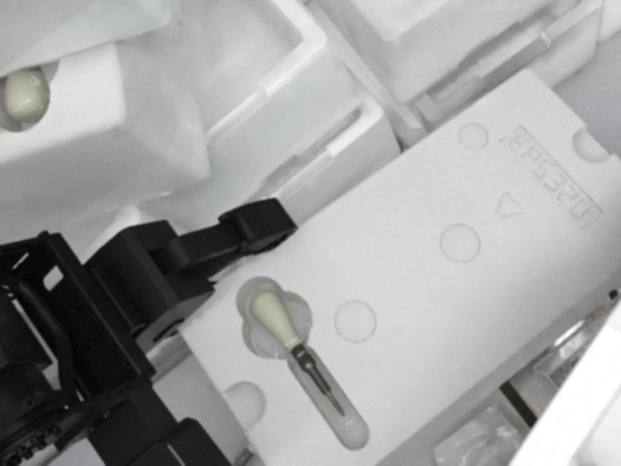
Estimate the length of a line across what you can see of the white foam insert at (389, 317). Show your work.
Actual span ~ 32.7 cm
Edges: (239, 423), (618, 157)
Apparent span = sqrt((618 - 239)**2 + (423 - 157)**2) = 463 px
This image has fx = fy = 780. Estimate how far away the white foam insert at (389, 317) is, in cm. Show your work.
Distance from the camera = focal length * actual span / apparent span = 780 * 32.7 / 463 = 55.1 cm
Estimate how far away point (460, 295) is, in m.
0.54
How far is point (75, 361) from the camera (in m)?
0.43
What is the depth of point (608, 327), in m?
0.22
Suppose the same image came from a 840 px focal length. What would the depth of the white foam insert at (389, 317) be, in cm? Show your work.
Distance from the camera = focal length * actual span / apparent span = 840 * 32.7 / 463 = 59.3 cm
